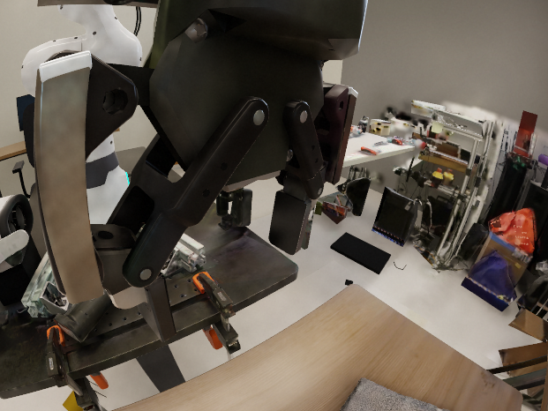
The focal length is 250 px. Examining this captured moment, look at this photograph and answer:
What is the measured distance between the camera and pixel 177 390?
10.48 inches

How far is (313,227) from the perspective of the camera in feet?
6.759

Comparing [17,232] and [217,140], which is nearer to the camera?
[217,140]

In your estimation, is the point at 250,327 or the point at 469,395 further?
the point at 250,327

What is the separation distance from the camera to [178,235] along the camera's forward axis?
0.071m

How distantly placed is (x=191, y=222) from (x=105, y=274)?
30 mm

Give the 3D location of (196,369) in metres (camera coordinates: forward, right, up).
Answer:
(0.904, -0.336, -0.714)

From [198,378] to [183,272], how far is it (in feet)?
0.618

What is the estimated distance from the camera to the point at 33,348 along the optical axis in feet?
0.703

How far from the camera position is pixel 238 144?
7.0 centimetres

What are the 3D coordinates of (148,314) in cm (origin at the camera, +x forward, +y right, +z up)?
(8.4, -4.9, -4.2)

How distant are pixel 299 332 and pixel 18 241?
46.7 centimetres

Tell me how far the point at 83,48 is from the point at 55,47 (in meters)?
0.057

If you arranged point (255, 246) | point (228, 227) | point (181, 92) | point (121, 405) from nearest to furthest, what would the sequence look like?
point (181, 92) → point (255, 246) → point (228, 227) → point (121, 405)

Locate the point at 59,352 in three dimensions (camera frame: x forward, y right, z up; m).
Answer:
(0.214, -0.291, -0.199)

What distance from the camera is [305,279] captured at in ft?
4.940

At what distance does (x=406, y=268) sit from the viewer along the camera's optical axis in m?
1.619

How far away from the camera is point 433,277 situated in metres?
1.525

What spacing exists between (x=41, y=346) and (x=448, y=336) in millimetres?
1662

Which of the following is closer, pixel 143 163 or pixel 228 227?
pixel 143 163

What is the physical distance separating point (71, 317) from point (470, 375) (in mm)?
626

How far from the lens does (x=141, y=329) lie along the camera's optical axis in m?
0.308

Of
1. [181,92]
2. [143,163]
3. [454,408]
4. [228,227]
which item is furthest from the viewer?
[228,227]
